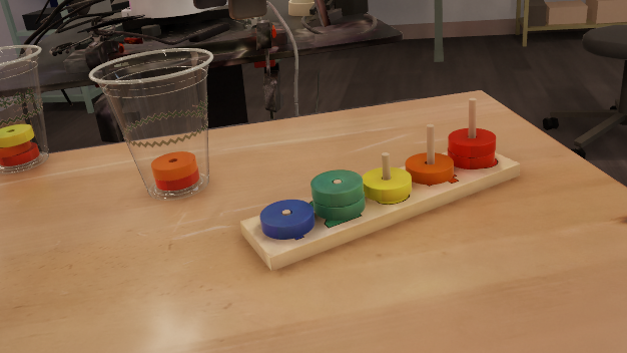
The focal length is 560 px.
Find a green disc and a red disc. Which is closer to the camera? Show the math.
Green disc: pixel (321, 188), depth ≈ 38.4 cm
Red disc: pixel (470, 148), depth ≈ 42.6 cm
Compare the depths: 38.4 < 42.6
Closer: green disc
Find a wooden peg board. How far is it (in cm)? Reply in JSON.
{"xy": [330, 234], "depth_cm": 36.8}
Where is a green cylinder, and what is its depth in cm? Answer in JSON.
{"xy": [338, 213], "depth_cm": 38.0}
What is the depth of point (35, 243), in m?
0.415
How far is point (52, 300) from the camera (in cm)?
34.9
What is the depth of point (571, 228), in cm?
36.9
